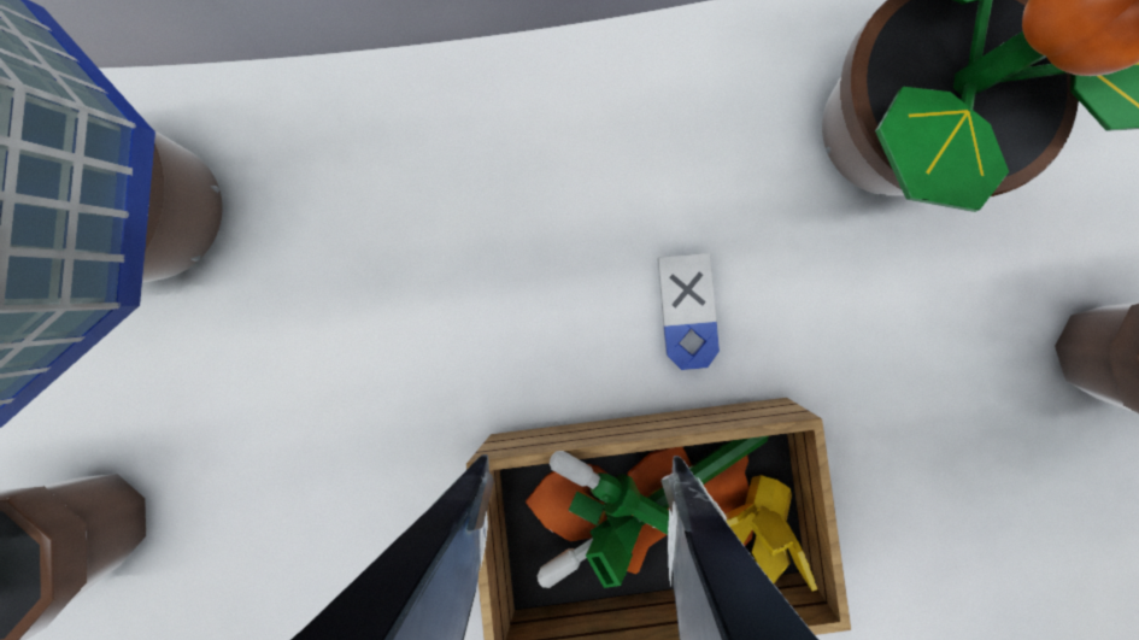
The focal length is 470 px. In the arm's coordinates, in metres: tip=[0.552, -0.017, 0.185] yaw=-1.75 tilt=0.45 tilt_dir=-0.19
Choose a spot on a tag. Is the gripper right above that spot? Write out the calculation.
Tag: pixel (677, 303)
Going straight down, the gripper lands at: (597, 379)
Error right in the image ≈ 0.036 m
Error up in the image ≈ 0.035 m
Image right, in the arm's axes = (cos(yaw), sin(yaw)) = (cos(-1.75), sin(-1.75)) = (-0.178, -0.984)
Image up, in the arm's axes = (-sin(yaw), cos(yaw)) = (0.984, -0.178)
Move = error right × image right + error up × image up = 0.036 × (-0.178, -0.984) + 0.035 × (0.984, -0.178) = (0.028, -0.042) m
Goal = tip + move = (0.552, -0.017) + (0.028, -0.042) = (0.580, -0.059) m
Length of the move = √(0.028² + (-0.042)²) = 0.050 m
Lined up (within 0.02 m)? 0.050 ≥ 0.02, so no
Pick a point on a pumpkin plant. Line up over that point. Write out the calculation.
Pumpkin plant: pixel (1125, 22)
Going straight down, the gripper lands at: (597, 379)
Error right in the image ≈ 0.131 m
Error up in the image ≈ 0.106 m
Image right, in the arm's axes = (cos(yaw), sin(yaw)) = (cos(-1.75), sin(-1.75)) = (-0.178, -0.984)
Image up, in the arm's axes = (-sin(yaw), cos(yaw)) = (0.984, -0.178)
Move = error right × image right + error up × image up = 0.131 × (-0.178, -0.984) + 0.106 × (0.984, -0.178) = (0.081, -0.148) m
Goal = tip + move = (0.552, -0.017) + (0.081, -0.148) = (0.633, -0.165) m
Length of the move = √(0.081² + (-0.148)²) = 0.169 m
Lined up already (within 0.02 m)? 0.169 ≥ 0.02, so no
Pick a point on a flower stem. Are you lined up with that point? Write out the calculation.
Flower stem: pixel (609, 555)
Going straight down, the gripper lands at: (597, 379)
Error right in the image ≈ 0.006 m
Error up in the image ≈ -0.057 m
Image right, in the arm's axes = (cos(yaw), sin(yaw)) = (cos(-1.75), sin(-1.75)) = (-0.178, -0.984)
Image up, in the arm's axes = (-sin(yaw), cos(yaw)) = (0.984, -0.178)
Move = error right × image right + error up × image up = 0.006 × (-0.178, -0.984) + (-0.057) × (0.984, -0.178) = (-0.057, 0.004) m
Goal = tip + move = (0.552, -0.017) + (-0.057, 0.004) = (0.495, -0.013) m
Length of the move = √((-0.057)² + 0.004²) = 0.057 m
Lined up (within 0.02 m)? 0.057 ≥ 0.02, so no
